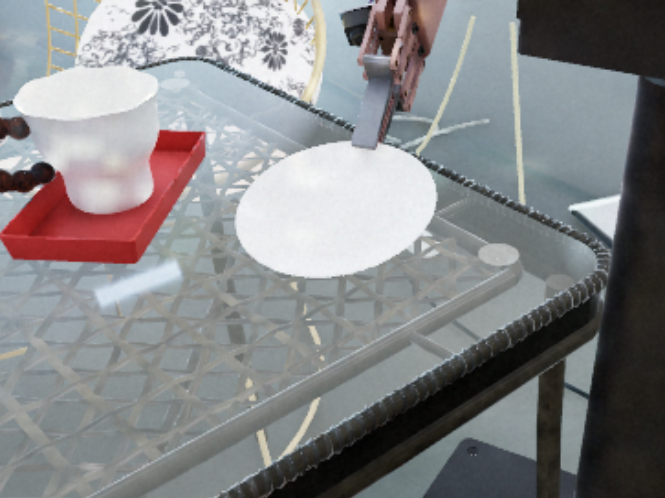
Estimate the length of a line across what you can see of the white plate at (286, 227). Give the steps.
Real size ≈ 15.2 cm
Edge pixels: (238, 208), (434, 208)
Size in the image = 434 - 238 = 196 px
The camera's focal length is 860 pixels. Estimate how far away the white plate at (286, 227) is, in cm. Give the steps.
Depth = focal length · real size / size in the image = 860 · 15.2 / 196 = 66.7 cm
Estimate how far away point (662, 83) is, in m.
0.314
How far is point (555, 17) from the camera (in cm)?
23.9
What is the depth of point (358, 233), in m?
0.646
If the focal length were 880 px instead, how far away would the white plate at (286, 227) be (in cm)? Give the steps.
Depth = focal length · real size / size in the image = 880 · 15.2 / 196 = 68.2 cm
